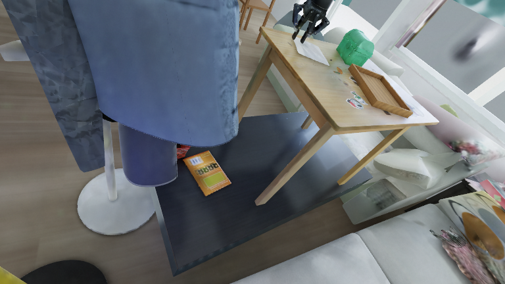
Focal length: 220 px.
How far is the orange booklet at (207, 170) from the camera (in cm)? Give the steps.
True span ≈ 13.0 cm
Edges: (194, 179), (218, 164)
Span in the image = √((218 - 194)² + (179 - 164)²) = 28 px
Distance from the camera = focal length × true span / span in the image = 220 × 13.0 / 28 = 102.1 cm
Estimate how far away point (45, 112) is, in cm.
128.5
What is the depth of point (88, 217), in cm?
101.0
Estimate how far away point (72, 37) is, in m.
0.37
